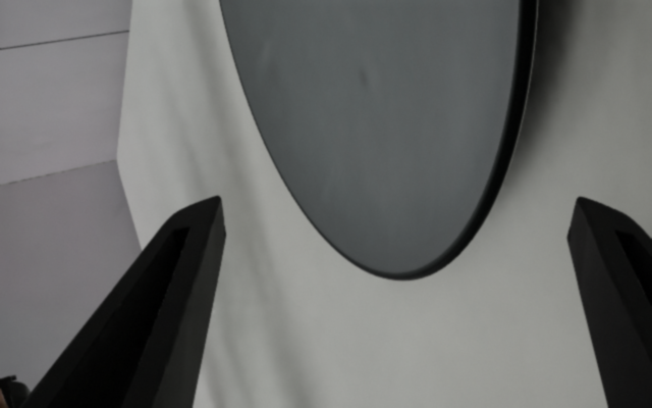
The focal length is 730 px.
Give me the range from the camera to the point at (512,278). (Unit: m) Number only. -> 0.222
Distance from the point at (580,67) to the point at (71,214)? (Unit: m) Number only. -> 0.979
Work out how far the point at (580,67) is from the camera's viewpoint. (Unit: m) Number only. -> 0.175
Judging from the image, how far is the point at (644,158) from the point at (162,205)? (Unit: m) Number only. -> 0.660
Compared with the point at (149,222), is the point at (644,158) farther from the camera? -> no
In terms of distance from the camera, by what margin does the point at (162,205) exceed the point at (480,107)? (Unit: m) Number only. -> 0.584
